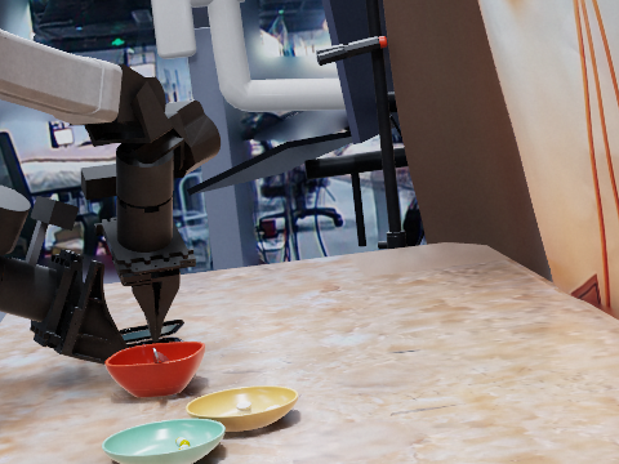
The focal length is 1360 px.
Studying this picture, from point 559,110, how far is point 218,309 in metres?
0.521

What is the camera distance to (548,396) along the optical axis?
1.160m

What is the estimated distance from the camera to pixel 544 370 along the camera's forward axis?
1.249 metres

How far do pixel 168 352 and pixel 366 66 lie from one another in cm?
130.3

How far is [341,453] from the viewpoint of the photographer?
1.065 meters

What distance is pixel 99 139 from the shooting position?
1366mm

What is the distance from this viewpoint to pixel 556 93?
148.6 centimetres

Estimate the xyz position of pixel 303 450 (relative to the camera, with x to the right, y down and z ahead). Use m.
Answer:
(-0.005, 0.174, 1.083)

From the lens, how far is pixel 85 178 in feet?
4.739

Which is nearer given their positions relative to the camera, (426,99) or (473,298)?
(473,298)

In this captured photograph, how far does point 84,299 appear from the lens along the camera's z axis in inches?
54.59

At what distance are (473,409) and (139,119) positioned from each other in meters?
0.434

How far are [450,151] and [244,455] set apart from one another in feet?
3.374

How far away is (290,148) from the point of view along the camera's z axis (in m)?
2.467

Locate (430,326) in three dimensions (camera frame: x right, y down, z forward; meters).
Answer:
(0.133, 0.104, 1.497)

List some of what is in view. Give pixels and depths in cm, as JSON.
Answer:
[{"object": "red square dish", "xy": [177, 371], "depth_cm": 129.3}, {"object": "yellow round dish", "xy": [206, 404], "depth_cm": 121.3}]

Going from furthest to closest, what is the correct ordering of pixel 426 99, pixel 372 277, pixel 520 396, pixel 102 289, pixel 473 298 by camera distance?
pixel 426 99 → pixel 372 277 → pixel 473 298 → pixel 102 289 → pixel 520 396

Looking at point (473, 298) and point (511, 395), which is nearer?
point (511, 395)
